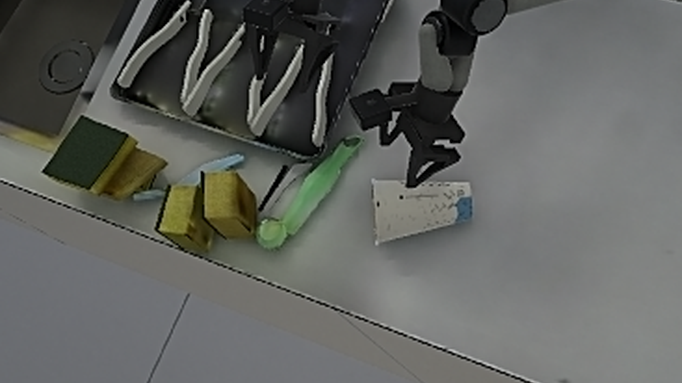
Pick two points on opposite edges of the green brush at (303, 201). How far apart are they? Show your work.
Physical size ~ 20.7 cm
Endpoints: (262, 245), (363, 139)
Apparent size = sqrt((363 - 262)**2 + (245 - 139)**2) = 146 px
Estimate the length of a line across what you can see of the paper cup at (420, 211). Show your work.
Physical size ~ 13.2 cm
Endpoints: (373, 211), (472, 211)
Apparent size = 472 - 373 = 99 px
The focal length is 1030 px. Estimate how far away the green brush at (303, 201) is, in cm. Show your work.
Distance = focal length * physical size / apparent size = 1030 * 20.7 / 146 = 146.0 cm
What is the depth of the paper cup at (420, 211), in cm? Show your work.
Distance = focal length * physical size / apparent size = 1030 * 13.2 / 99 = 137.3 cm
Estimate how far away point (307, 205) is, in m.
1.452
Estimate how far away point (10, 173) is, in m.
1.578
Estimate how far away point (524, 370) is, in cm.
132.0
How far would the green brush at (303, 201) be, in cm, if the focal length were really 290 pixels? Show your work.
Distance = focal length * physical size / apparent size = 290 * 20.7 / 146 = 41.1 cm
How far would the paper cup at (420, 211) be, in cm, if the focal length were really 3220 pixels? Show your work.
Distance = focal length * physical size / apparent size = 3220 * 13.2 / 99 = 429.3 cm
